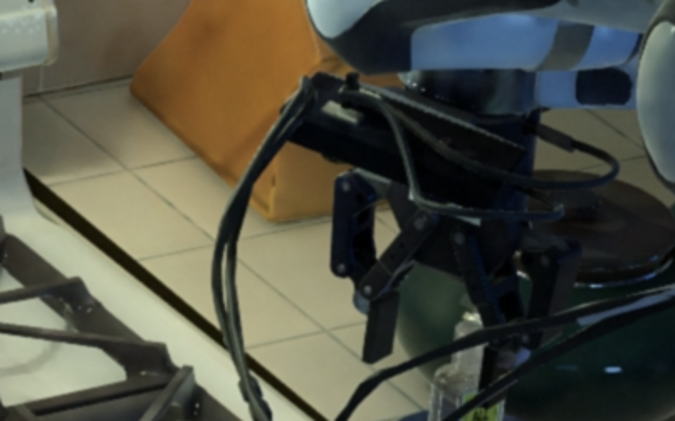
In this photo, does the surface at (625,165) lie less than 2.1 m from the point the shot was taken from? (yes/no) no
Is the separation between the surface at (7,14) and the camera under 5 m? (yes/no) yes
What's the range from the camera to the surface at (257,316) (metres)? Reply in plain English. It's about 3.06 m away.
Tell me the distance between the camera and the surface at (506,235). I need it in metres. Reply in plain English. Estimated at 2.62 m.
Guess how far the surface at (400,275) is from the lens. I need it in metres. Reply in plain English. Somewhere near 2.69 m.
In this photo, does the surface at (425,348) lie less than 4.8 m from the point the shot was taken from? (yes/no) yes
